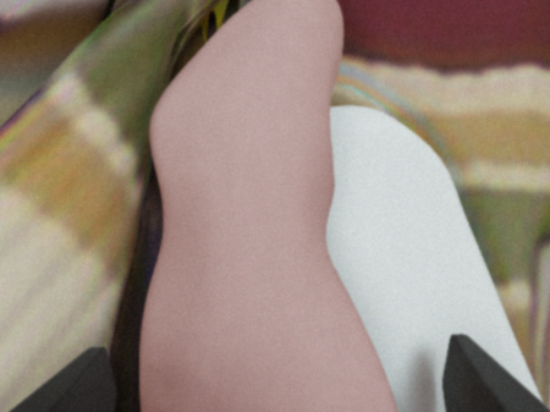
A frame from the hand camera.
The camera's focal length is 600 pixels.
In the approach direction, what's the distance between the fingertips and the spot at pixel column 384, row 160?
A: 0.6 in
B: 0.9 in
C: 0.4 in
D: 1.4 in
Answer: D
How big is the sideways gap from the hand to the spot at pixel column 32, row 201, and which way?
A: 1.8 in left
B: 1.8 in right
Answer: A
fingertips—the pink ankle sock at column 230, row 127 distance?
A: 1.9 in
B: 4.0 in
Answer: A
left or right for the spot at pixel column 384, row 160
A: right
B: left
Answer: A
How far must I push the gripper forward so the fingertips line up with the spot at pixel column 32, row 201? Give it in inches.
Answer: 0.6 in
